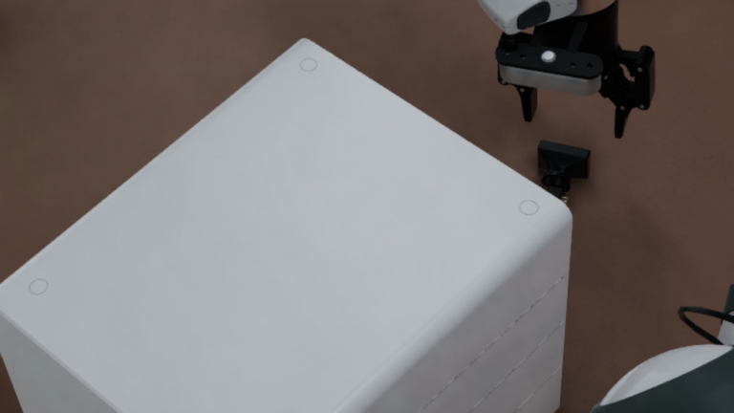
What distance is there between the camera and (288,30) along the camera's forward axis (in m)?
1.841

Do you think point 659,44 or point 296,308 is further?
point 659,44

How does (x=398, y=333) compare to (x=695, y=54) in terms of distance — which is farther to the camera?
(x=695, y=54)

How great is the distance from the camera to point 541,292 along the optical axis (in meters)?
1.319

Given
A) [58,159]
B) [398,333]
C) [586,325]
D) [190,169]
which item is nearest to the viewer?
[398,333]

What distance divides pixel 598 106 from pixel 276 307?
0.611 metres

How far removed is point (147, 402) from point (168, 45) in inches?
28.41

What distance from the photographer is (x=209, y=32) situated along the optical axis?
1847 mm

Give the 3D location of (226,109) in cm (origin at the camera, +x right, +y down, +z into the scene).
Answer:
(-11.2, -7.7, 136.1)

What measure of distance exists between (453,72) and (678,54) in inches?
9.22

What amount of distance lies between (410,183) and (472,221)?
0.060 meters

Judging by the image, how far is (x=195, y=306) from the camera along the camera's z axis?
1.240 meters

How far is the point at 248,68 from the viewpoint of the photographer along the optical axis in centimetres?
180.8

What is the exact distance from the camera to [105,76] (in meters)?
1.815

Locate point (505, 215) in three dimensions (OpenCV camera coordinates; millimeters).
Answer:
(103, 7, 1279)

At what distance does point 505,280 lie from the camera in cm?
125.5

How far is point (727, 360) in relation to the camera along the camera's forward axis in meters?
0.759

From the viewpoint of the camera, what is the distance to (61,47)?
1848mm

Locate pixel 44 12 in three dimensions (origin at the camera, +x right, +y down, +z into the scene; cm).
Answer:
(-35.6, -21.3, 188.5)

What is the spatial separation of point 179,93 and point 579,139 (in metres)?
0.420

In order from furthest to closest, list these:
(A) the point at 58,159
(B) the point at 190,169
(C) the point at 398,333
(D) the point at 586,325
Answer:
(A) the point at 58,159 → (D) the point at 586,325 → (B) the point at 190,169 → (C) the point at 398,333

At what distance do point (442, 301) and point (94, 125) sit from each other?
0.652 meters

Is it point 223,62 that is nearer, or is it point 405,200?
point 405,200
